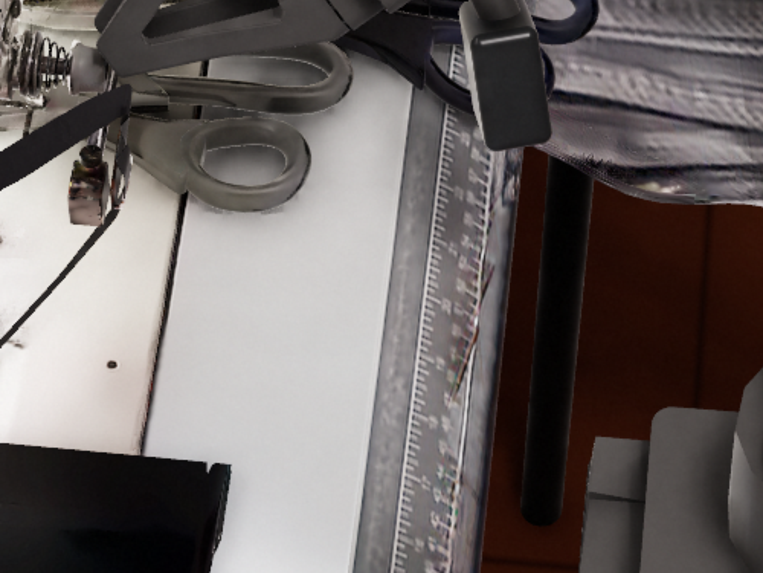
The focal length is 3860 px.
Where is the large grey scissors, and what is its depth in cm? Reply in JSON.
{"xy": [164, 144], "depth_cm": 139.9}
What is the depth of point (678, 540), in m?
1.056
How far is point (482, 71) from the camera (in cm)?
127.4
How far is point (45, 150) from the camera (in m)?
1.236
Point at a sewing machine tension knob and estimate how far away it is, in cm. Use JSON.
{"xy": [90, 71], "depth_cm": 127.2}
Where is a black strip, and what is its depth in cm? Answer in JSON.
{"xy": [41, 145], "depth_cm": 123.6}
